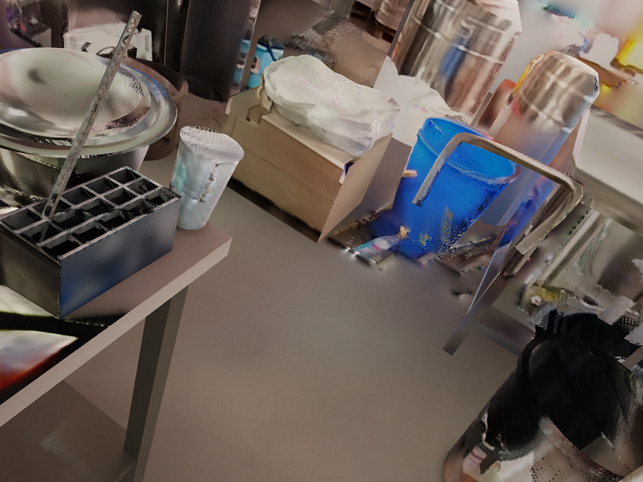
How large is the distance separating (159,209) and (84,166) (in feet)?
0.430

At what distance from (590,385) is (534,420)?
353 mm

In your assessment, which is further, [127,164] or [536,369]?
[536,369]

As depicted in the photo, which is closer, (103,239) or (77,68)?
(103,239)

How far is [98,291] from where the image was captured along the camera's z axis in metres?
0.576

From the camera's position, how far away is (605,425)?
1356 mm

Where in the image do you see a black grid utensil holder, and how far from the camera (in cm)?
(113, 230), 53.9 cm

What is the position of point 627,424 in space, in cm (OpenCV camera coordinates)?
(78.1, 46.8, 130.4)

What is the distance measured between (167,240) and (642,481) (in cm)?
53.8

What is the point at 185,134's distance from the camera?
0.651 m

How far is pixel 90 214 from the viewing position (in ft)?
1.790

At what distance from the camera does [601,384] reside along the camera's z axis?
135.4cm

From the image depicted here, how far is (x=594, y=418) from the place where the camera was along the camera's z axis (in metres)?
1.380

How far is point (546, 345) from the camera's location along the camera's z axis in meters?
1.313

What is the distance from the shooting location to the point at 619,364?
131.9 centimetres

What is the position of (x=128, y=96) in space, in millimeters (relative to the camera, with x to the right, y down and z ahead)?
(-262, -197, 693)

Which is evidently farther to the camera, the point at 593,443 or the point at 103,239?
the point at 593,443

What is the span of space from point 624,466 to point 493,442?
1.120 ft
